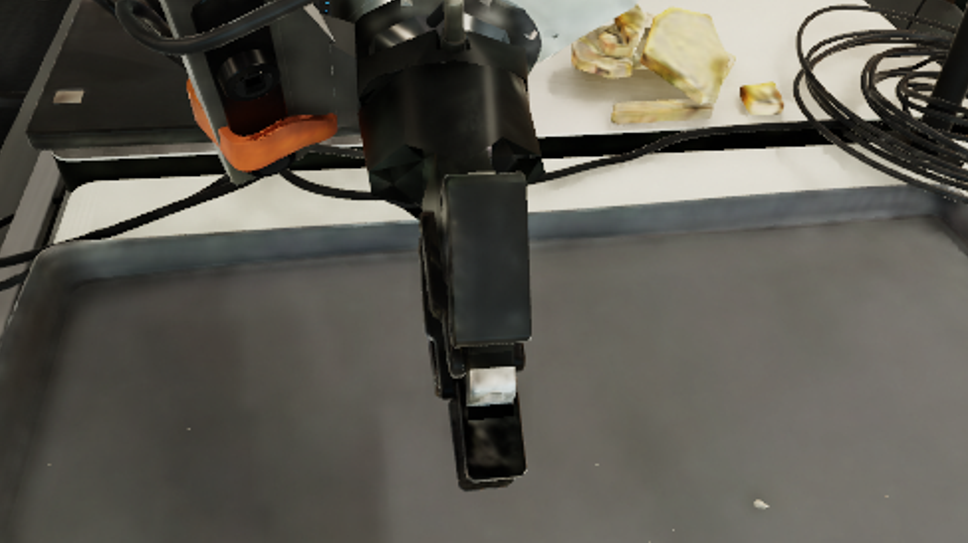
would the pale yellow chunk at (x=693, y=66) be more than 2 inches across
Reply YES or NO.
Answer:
YES.
